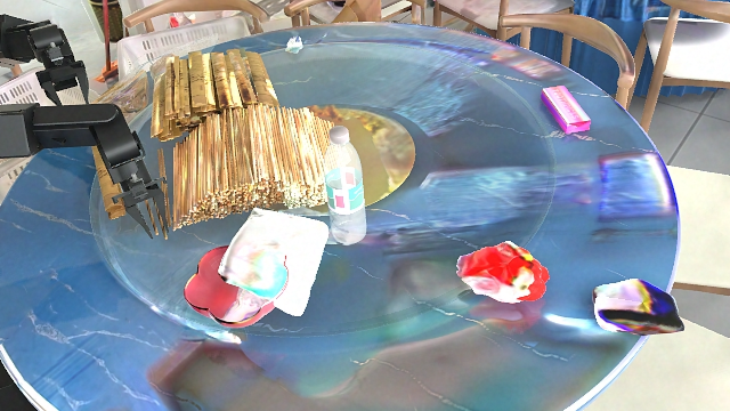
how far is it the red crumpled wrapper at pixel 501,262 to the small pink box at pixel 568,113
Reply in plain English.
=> In the real scene, the red crumpled wrapper at pixel 501,262 and the small pink box at pixel 568,113 are separated by 0.531 m, point to point.
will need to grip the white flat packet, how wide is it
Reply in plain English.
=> Edge to edge, the white flat packet spans about 0.157 m.
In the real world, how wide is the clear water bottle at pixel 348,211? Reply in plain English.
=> From the image, the width of the clear water bottle at pixel 348,211 is estimated at 0.064 m.
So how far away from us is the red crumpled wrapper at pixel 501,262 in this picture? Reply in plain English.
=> Looking through the camera, the red crumpled wrapper at pixel 501,262 is about 1.134 m away.
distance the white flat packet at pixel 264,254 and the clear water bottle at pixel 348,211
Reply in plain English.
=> The distance separating the white flat packet at pixel 264,254 and the clear water bottle at pixel 348,211 is roughly 0.164 m.
